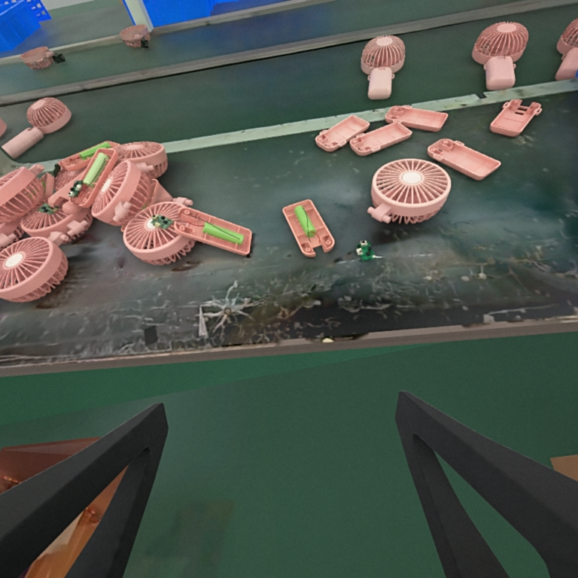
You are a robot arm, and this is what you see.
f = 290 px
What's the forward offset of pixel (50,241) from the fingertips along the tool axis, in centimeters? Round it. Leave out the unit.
29
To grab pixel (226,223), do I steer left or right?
left
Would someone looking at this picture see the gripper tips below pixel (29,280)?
yes
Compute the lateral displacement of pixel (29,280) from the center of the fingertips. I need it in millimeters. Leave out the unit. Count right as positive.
-304
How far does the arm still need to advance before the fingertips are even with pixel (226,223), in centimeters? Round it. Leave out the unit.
30
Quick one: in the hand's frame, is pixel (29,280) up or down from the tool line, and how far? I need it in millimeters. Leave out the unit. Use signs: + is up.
-31
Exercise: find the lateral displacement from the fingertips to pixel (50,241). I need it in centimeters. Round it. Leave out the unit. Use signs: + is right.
-31
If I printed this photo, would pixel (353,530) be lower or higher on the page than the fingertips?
lower
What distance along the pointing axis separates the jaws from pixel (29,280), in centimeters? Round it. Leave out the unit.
25
